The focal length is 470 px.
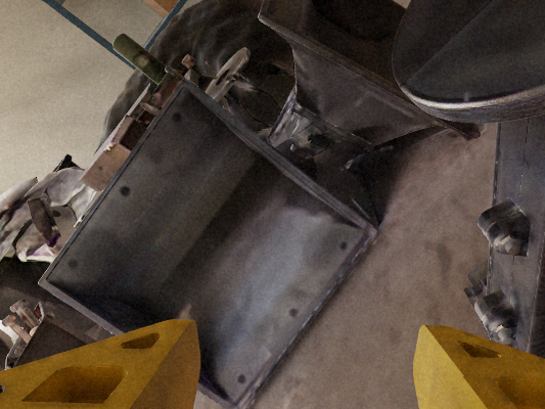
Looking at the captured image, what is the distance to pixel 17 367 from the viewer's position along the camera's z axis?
73 mm

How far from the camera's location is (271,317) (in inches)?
18.54

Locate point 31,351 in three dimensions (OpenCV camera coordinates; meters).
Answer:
(-0.420, 0.255, 0.826)

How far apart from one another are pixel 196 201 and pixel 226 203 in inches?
1.24

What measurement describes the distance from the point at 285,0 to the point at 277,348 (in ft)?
1.104

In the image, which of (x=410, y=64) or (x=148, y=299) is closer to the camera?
(x=410, y=64)

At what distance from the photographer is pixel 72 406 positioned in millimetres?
62

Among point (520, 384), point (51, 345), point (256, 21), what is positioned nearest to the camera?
point (520, 384)

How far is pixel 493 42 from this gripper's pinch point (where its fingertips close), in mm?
89

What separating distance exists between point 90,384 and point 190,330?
21 millimetres

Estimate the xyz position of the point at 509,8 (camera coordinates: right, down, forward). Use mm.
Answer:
(62, -51, 122)

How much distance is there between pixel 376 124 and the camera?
17.57 inches

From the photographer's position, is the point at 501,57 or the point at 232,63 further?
the point at 232,63

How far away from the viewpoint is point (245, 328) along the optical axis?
47.9 centimetres

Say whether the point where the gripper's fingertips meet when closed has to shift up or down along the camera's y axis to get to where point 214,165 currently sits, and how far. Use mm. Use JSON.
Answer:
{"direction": "up", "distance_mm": 69}

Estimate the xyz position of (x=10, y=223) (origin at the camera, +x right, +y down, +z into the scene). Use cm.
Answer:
(-53.2, 3.9, 96.5)

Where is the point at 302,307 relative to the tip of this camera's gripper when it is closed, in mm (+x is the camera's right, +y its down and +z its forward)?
(23, 75, 374)

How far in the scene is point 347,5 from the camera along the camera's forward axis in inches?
23.01

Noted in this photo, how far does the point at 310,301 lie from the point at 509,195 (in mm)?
313

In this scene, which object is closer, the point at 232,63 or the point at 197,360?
the point at 197,360

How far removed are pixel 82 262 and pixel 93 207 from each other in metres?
0.055

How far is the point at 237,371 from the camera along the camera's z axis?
47.3cm

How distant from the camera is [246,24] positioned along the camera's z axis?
93.7 centimetres

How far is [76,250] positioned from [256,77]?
41.1 centimetres

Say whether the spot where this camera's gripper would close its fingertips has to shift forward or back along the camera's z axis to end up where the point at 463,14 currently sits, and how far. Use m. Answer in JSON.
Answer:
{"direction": "forward", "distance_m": 0.043}

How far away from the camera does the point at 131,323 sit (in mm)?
476

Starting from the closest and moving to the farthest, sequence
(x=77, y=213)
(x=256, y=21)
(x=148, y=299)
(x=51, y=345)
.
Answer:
(x=148, y=299) < (x=51, y=345) < (x=256, y=21) < (x=77, y=213)
